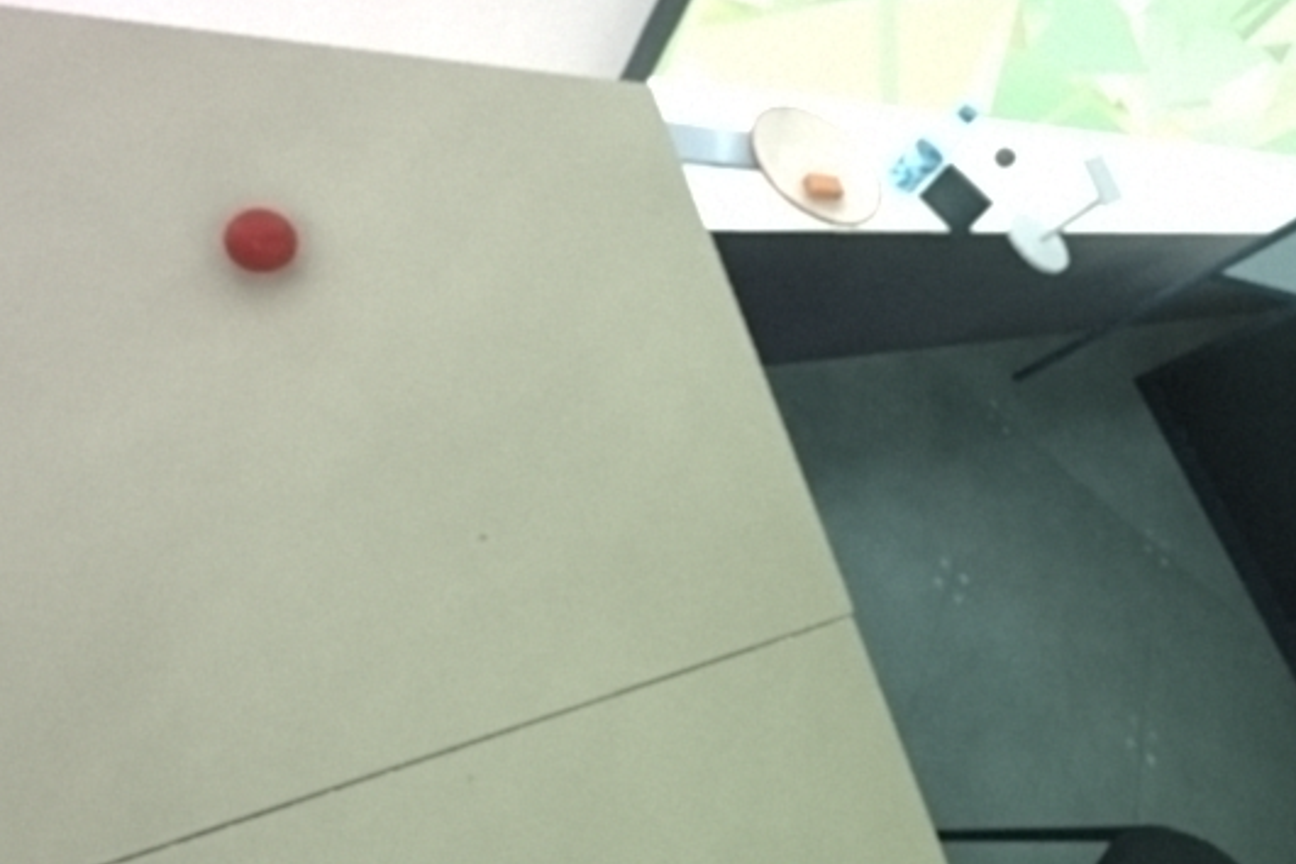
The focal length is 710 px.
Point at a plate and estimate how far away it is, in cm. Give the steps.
Pixel: (779, 128)
Edge pixels: (755, 117), (875, 213)
Span in the image = sqrt((875 - 755)^2 + (213 - 117)^2) = 154 px
Actual span: about 23.0 cm
Depth = focal length * actual span / span in the image = 710 * 23.0 / 154 = 106.0 cm
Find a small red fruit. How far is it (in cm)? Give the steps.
Pixel: (267, 242)
Edge pixels: (261, 207), (261, 273)
Span in the image = 273 - 207 = 66 px
Actual span: about 3.1 cm
Depth = focal length * actual span / span in the image = 710 * 3.1 / 66 = 33.3 cm
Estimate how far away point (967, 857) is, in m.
1.157
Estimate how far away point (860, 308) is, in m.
1.364
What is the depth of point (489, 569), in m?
0.327
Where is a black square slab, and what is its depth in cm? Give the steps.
Pixel: (945, 203)
Edge pixels: (934, 178), (978, 221)
Span in the image = sqrt((978 - 934)^2 + (221 - 178)^2) = 62 px
Actual span: about 9.6 cm
Depth = focal length * actual span / span in the image = 710 * 9.6 / 62 = 109.9 cm
